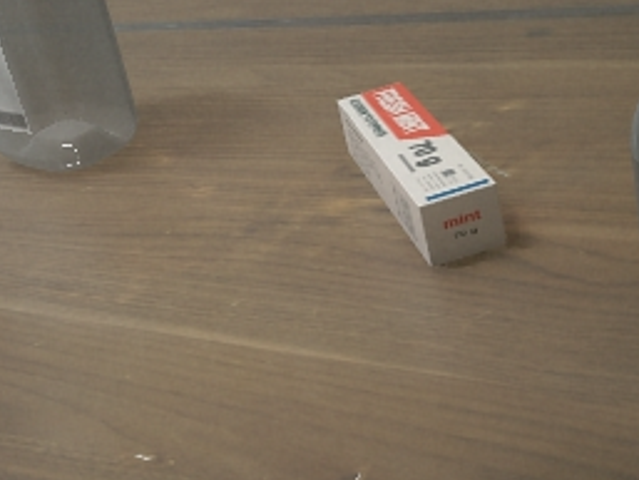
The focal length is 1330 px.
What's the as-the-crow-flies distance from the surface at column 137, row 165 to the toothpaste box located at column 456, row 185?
241 millimetres
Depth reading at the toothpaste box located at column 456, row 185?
555 millimetres
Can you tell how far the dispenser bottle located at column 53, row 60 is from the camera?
711 millimetres
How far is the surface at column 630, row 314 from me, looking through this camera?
495 millimetres
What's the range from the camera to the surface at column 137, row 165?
736 millimetres
